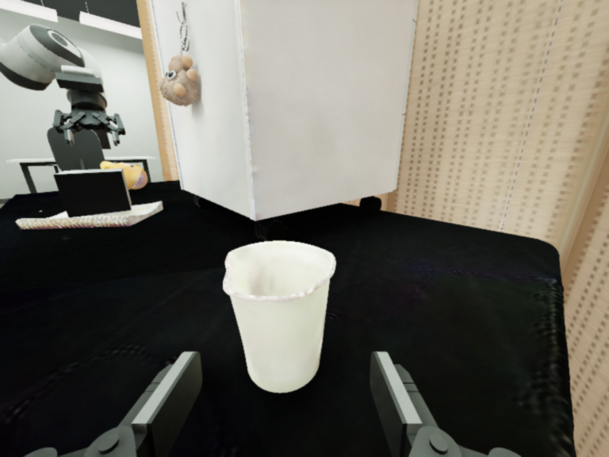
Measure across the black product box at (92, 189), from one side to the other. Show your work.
Actual size ≈ 9.6 cm
Edge pixels: (90, 169), (95, 214)
Size in the image = √((95 − 90)² + (214 − 169)²) = 45 px
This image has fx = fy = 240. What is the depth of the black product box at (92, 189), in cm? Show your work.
Depth = focal length × actual size ÷ size in the image = 240 × 9.6 ÷ 45 = 51.2 cm
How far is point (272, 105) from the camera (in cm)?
31.2
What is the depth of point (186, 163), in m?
0.54
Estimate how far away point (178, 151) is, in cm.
57.3
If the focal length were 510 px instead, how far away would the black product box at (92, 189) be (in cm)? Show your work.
Depth = focal length × actual size ÷ size in the image = 510 × 9.6 ÷ 45 = 108.8 cm
